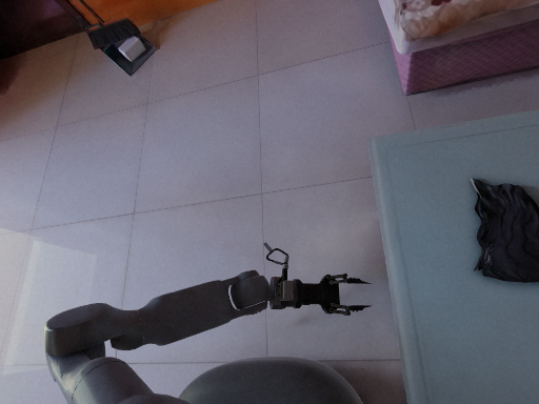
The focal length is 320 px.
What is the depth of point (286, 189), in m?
1.241
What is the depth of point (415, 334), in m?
0.575
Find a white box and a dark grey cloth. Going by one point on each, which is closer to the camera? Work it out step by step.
White box: pixel (135, 45), depth ≈ 173.6 cm
Dark grey cloth: pixel (512, 250), depth ≈ 56.3 cm
Compare the depths: 56.3 < 173.6
Closer: dark grey cloth
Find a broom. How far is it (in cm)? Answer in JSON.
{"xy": [125, 27], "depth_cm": 171.8}
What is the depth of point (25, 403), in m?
1.254
